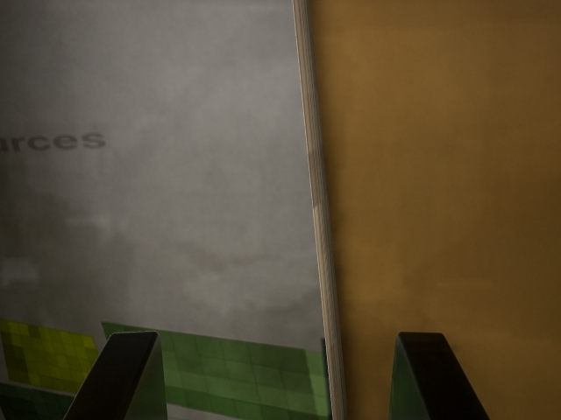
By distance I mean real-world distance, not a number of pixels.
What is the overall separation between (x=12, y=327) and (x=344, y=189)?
0.393 feet

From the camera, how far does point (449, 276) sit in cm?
11.8

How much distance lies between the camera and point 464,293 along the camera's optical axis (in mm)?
118

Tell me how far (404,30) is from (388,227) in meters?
0.042

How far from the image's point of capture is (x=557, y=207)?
10.5 centimetres

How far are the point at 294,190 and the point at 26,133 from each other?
3.01 inches

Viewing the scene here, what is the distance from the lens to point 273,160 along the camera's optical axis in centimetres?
11.5

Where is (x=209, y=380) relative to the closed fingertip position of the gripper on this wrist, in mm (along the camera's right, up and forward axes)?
(-19, -19, 58)

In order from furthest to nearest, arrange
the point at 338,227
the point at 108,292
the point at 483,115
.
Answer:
the point at 108,292 > the point at 338,227 > the point at 483,115

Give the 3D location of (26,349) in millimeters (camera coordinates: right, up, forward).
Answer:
(-82, -45, 172)

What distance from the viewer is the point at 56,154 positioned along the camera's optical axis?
0.139 metres

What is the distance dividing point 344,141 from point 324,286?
0.110 feet

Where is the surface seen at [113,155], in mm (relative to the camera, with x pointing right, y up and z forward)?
(-41, 14, 132)

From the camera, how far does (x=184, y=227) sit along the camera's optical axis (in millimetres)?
130

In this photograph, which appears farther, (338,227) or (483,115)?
(338,227)

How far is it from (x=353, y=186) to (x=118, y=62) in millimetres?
61

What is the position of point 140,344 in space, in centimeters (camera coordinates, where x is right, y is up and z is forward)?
(-2.0, -1.9, 7.6)

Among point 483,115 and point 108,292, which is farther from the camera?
point 108,292

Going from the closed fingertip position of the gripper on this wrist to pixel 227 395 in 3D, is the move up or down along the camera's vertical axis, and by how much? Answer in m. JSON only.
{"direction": "down", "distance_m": 0.023}

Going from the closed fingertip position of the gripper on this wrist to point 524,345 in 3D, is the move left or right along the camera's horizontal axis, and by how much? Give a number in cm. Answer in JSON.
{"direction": "right", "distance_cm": 5.4}

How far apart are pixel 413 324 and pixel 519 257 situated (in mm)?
29

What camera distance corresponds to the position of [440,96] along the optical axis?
0.106 meters

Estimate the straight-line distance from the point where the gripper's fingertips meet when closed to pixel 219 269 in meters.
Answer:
0.048

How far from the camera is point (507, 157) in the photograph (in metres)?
0.105

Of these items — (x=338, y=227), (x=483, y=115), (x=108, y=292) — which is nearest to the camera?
(x=483, y=115)

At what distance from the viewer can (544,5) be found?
0.310 feet

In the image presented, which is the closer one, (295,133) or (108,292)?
(295,133)
